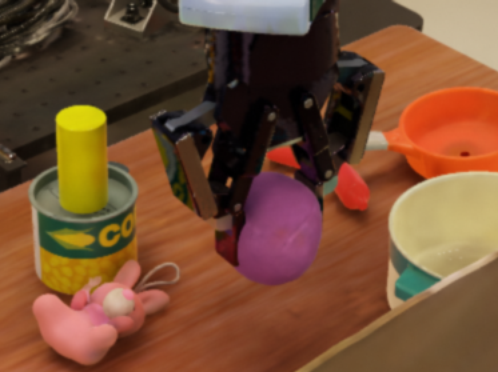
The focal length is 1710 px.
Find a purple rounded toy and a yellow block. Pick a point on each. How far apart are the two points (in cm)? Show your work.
Purple rounded toy: pixel (295, 240), depth ≈ 95.9 cm
Yellow block: pixel (90, 172), depth ≈ 100.6 cm
Difference in the image plane ≈ 12.8 cm
Depth difference = 100.6 − 95.9 = 4.7 cm
Distance = √(difference in the image plane² + depth difference²) = √(12.8² + 4.7²) = 13.6 cm
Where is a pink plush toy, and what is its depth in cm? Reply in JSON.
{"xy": [95, 334], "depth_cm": 96.1}
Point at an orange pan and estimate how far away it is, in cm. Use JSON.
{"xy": [453, 118], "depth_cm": 120.9}
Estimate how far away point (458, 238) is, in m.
1.083
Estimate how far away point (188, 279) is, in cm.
105.7
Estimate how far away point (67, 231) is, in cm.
101.0
